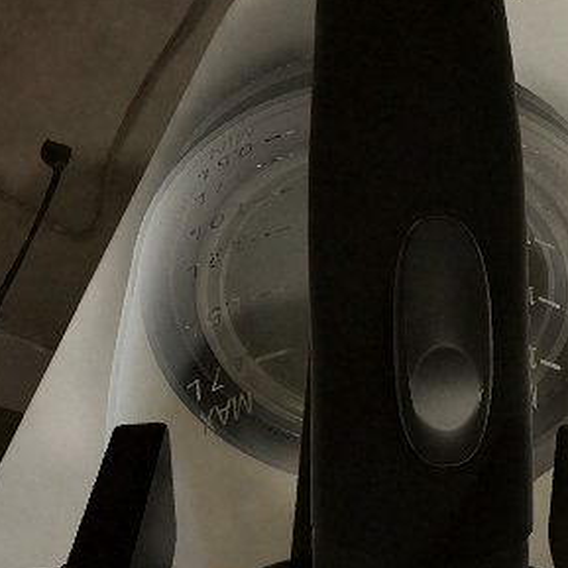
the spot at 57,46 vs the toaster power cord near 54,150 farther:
The spot at 57,46.
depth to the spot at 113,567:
12.3 centimeters.
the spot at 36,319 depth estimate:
135.9 centimeters.
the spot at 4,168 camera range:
122.7 centimeters.
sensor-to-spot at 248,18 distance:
31.1 centimeters.
